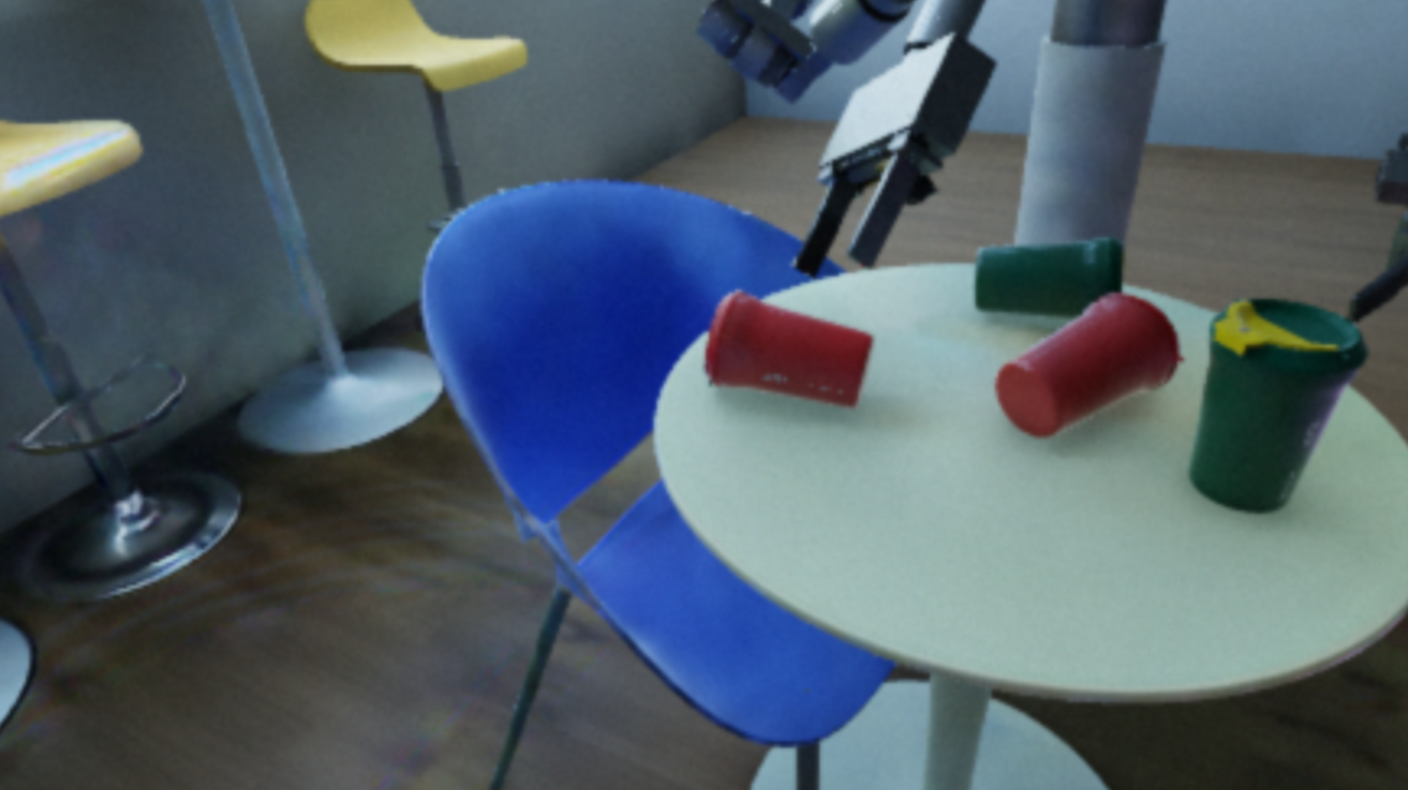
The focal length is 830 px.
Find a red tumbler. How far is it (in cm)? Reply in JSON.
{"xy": [762, 352], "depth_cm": 70.2}
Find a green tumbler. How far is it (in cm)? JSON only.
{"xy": [1256, 469], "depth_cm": 56.5}
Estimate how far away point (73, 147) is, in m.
1.335
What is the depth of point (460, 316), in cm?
86.7
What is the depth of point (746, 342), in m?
0.704
